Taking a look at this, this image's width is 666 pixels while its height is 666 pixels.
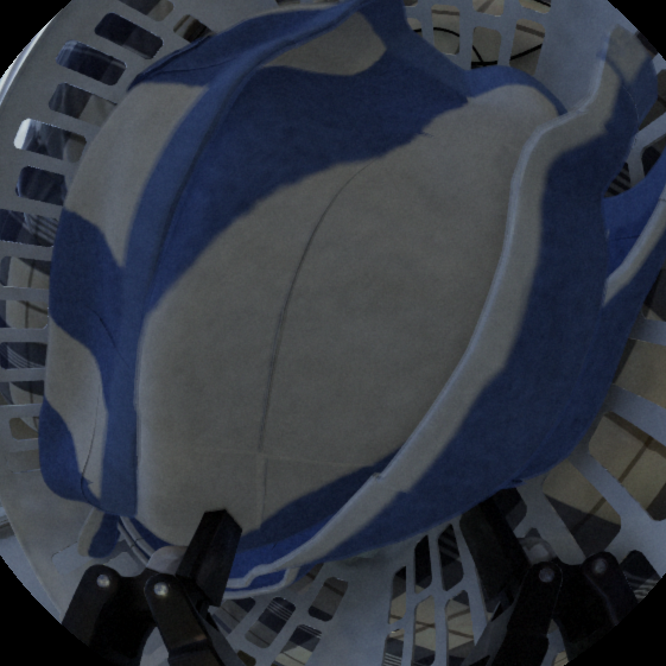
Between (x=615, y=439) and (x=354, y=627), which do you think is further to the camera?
(x=354, y=627)

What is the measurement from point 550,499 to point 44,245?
2.520ft

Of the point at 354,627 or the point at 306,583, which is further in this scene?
the point at 306,583

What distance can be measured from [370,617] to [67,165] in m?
0.432

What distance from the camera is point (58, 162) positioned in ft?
0.367

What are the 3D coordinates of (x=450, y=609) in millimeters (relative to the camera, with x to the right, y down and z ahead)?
(123, 304, 188)

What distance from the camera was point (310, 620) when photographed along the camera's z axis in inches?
6.22

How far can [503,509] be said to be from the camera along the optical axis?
17.0cm

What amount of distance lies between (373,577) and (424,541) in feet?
0.201

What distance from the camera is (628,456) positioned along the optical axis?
122 millimetres

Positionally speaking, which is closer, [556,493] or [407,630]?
[407,630]

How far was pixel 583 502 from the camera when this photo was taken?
139 mm

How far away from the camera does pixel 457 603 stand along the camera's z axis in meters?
0.184

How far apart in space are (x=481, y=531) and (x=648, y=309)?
193mm

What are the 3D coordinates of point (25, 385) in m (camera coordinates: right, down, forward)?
(-0.730, 0.140, 0.387)

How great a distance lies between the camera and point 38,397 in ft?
1.368

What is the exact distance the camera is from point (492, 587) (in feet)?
0.181

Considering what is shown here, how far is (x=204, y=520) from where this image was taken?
7.3cm

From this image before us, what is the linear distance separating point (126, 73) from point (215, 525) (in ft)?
0.947

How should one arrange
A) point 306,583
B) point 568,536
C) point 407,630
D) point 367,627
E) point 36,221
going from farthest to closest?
point 36,221 > point 306,583 > point 367,627 > point 407,630 > point 568,536

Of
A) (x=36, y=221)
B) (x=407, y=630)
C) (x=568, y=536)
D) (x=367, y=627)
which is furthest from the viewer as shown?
(x=36, y=221)

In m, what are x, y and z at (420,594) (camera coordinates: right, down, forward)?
(0.062, 0.194, 0.142)

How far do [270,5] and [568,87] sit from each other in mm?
253
